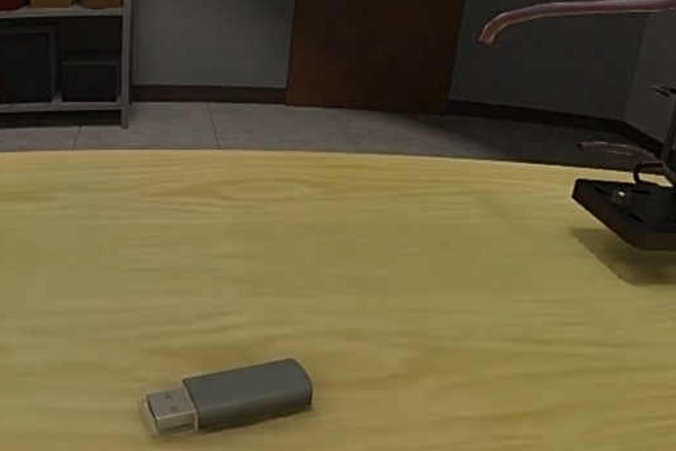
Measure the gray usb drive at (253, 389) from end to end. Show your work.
Real size: about 3.9 cm
Endpoints: (193, 403), (310, 378)
Size in the image = sqrt((310 - 193)^2 + (403 - 378)^2) = 120 px
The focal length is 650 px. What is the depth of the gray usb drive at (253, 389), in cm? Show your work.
Distance = focal length * real size / size in the image = 650 * 3.9 / 120 = 21.1 cm
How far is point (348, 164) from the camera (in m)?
0.41
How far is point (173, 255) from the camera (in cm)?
28.6
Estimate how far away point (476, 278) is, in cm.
29.6
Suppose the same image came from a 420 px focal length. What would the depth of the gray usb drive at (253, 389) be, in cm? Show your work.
Distance = focal length * real size / size in the image = 420 * 3.9 / 120 = 13.7 cm
